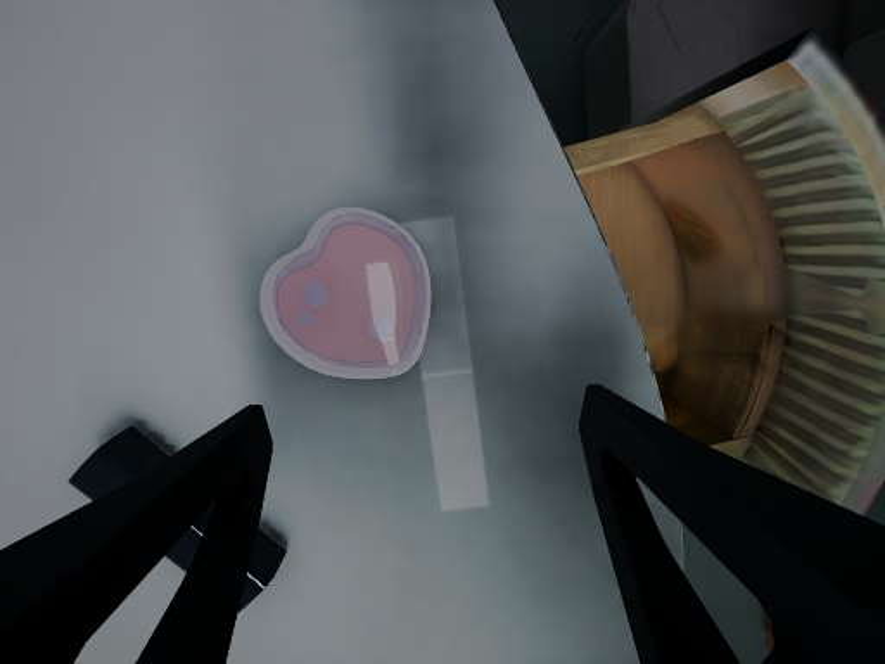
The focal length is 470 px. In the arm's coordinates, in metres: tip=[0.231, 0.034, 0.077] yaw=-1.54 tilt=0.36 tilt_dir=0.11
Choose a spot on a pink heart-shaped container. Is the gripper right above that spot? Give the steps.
Pink heart-shaped container: pixel (329, 308)
Where the gripper would land: (430, 357)
Offset right in the picture ~ -0.030 m
Offset up in the picture ~ 0.020 m
Picture right, in the arm's axes = (cos(yaw), sin(yaw)) = (cos(-1.54), sin(-1.54)) = (0.031, -1.000)
Picture up, in the arm's axes = (-sin(yaw), cos(yaw)) = (1.000, 0.031)
Move = offset right * picture right + offset up * picture up = -0.030 * (0.031, -1.000) + 0.020 * (1.000, 0.031) = (0.019, 0.031) m
Goal = tip + move = (0.231, 0.034) + (0.019, 0.031) = (0.250, 0.065) m
Distance to move = sqrt(0.019**2 + 0.031**2) = 0.036 m
Lined up (within 0.02 m)? 0.036 >= 0.02, so no
